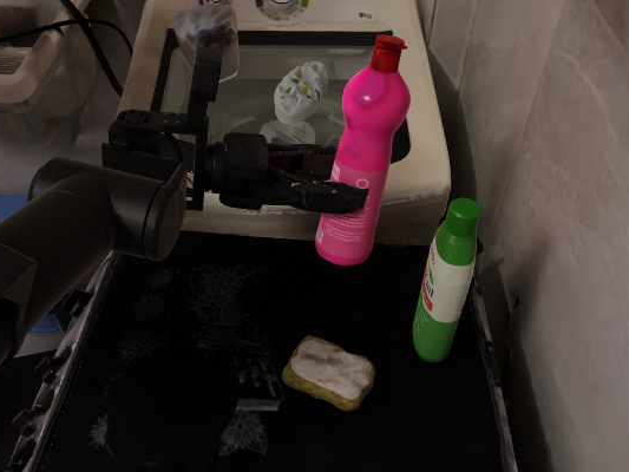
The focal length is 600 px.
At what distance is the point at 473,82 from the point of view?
1171 millimetres

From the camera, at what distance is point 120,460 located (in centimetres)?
60.7

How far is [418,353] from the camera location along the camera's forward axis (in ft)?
2.279

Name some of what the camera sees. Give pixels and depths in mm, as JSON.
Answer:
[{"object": "crumpled white bag", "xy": [299, 102], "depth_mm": 1029}, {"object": "yellow sponge", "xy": [332, 381], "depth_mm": 648}, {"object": "pink bottle", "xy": [386, 96], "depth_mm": 586}, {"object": "dark grey hose", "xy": [120, 89], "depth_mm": 1352}]

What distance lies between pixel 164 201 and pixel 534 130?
1.722 feet

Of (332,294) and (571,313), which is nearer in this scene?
(571,313)

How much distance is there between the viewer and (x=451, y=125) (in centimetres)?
136.0

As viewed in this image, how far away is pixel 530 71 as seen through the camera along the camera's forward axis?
0.836 meters

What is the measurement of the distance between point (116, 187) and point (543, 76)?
0.562 m

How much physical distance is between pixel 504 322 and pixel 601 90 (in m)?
0.415

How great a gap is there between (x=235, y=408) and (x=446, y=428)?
0.747 ft

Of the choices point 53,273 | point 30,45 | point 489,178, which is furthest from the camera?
point 30,45

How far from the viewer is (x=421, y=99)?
1.098 m

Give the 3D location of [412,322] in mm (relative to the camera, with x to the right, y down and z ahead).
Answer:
(121, 107, 736)

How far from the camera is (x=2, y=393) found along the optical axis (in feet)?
4.369

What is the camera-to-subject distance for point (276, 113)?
1.043 metres

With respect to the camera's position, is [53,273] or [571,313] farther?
[571,313]

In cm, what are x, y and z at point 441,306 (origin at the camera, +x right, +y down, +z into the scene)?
(13.2, 7.3, 61.8)
